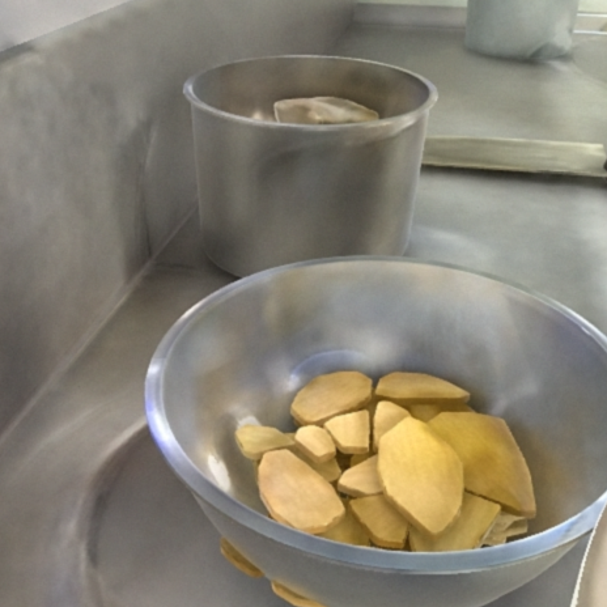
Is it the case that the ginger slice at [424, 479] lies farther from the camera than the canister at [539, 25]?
no

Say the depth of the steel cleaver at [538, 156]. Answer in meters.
0.636 meters

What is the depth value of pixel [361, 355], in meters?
0.354 meters

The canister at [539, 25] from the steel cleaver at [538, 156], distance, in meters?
0.400 meters

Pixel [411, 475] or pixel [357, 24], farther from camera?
pixel [357, 24]

